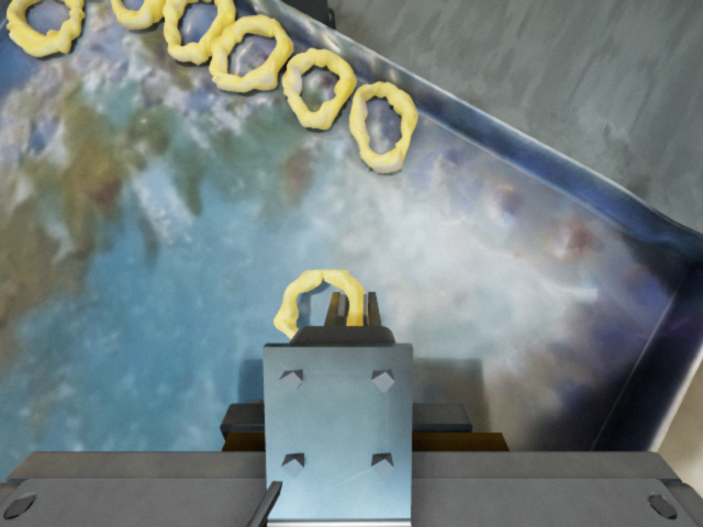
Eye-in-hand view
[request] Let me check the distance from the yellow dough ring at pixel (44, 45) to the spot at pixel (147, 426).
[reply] 11.1 in
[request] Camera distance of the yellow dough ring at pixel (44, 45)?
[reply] 8.2 in
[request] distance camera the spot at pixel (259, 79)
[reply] 7.7 in
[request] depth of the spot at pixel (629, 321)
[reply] 7.0 in
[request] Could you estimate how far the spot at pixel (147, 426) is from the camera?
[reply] 7.5 in
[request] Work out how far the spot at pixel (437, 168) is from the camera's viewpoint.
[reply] 7.6 in
